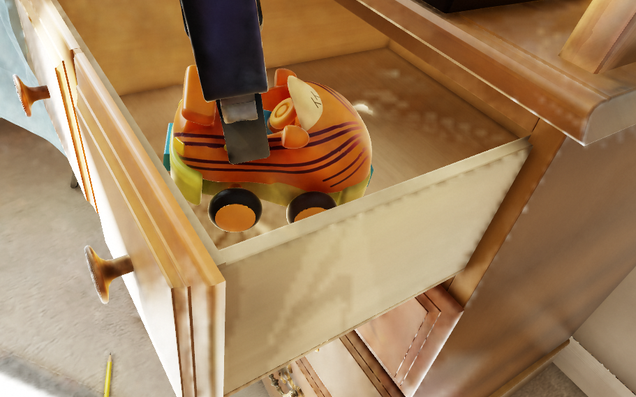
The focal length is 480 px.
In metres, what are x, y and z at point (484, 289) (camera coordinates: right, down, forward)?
(0.129, 0.071, 0.377)

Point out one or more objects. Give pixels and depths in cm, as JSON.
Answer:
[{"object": "yellow pencil", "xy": [108, 375], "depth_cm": 85.9}]

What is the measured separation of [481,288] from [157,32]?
362 millimetres

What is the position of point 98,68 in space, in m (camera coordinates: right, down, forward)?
(-0.128, -0.076, 0.276)

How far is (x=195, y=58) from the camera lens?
7.18 inches

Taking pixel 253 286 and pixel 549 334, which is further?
pixel 549 334

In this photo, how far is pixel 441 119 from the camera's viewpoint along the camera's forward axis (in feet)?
1.698

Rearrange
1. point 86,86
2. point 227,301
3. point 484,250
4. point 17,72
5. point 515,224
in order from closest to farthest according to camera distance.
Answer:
point 227,301
point 86,86
point 515,224
point 484,250
point 17,72

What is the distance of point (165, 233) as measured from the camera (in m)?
0.188

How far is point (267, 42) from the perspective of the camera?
523mm

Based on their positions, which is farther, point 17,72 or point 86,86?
point 17,72

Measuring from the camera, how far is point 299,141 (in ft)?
0.802

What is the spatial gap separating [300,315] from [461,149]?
293mm

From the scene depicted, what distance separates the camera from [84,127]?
0.825 ft

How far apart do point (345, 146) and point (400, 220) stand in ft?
0.161

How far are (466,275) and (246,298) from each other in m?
0.209

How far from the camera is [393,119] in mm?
503

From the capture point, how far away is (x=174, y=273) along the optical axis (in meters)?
0.183
